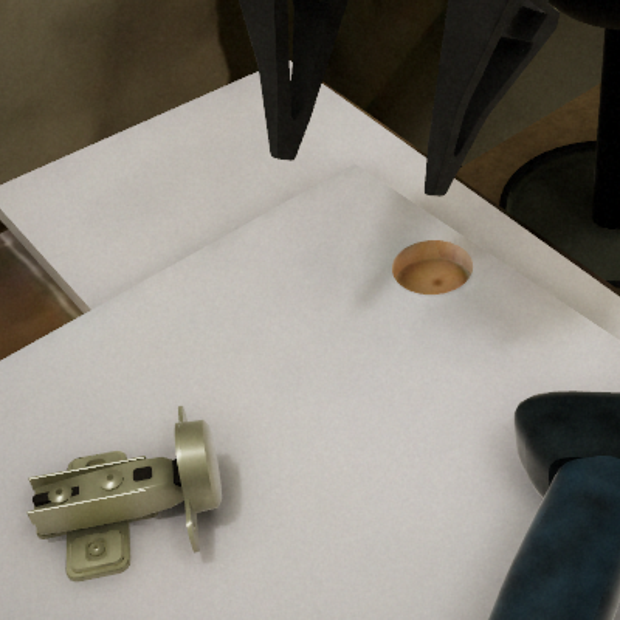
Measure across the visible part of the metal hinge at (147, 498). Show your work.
Real size: about 6.1 cm
Opposite edges: (66, 537), (218, 465)
Size in the image = sqrt((218 - 66)^2 + (537 - 465)^2) = 168 px
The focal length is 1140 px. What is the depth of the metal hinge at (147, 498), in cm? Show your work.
Depth = focal length * real size / size in the image = 1140 * 6.1 / 168 = 41.4 cm
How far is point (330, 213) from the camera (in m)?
0.527
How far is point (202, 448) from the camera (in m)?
0.390
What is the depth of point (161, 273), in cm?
50.0
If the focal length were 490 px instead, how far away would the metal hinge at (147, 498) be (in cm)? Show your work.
Depth = focal length * real size / size in the image = 490 * 6.1 / 168 = 17.8 cm
